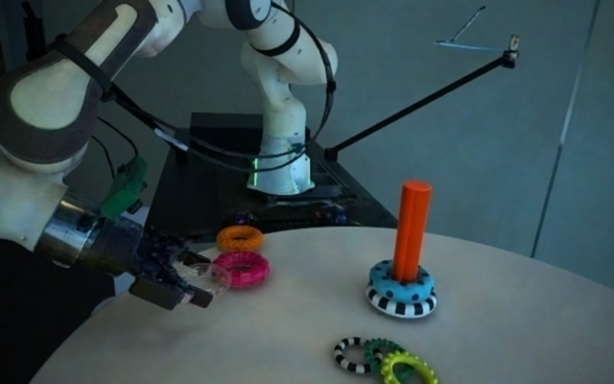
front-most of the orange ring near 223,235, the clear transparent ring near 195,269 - The clear transparent ring
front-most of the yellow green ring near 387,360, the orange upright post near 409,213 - The yellow green ring
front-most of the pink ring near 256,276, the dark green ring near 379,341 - The dark green ring
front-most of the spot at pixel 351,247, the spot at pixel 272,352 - The spot at pixel 272,352
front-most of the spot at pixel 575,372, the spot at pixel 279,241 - The spot at pixel 575,372
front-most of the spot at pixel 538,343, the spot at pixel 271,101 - The spot at pixel 538,343
